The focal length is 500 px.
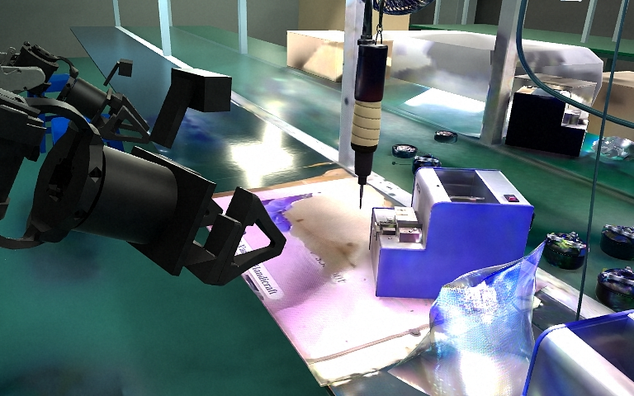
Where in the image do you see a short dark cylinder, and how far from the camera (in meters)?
[444, 138], 1.393 meters

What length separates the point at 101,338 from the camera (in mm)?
1687

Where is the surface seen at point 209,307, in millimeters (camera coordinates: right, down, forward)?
(-404, 410, 1869)

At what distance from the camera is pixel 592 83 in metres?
1.49

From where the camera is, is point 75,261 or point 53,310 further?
point 75,261

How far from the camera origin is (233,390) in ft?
4.89

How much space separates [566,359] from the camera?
37.9 cm

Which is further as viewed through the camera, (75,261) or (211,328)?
(75,261)

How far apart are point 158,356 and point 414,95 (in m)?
1.36

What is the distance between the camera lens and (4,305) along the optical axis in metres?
1.84

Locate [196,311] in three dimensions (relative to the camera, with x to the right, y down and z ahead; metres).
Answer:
(-0.447, 0.420, 1.843)

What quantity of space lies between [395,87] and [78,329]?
155.5 cm

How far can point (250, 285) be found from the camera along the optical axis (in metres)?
0.70

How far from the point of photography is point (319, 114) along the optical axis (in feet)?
5.46

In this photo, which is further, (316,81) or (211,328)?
(316,81)

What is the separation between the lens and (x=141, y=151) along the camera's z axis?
0.38m

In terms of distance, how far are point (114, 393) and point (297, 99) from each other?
1152mm

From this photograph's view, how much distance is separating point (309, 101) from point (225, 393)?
1.03m
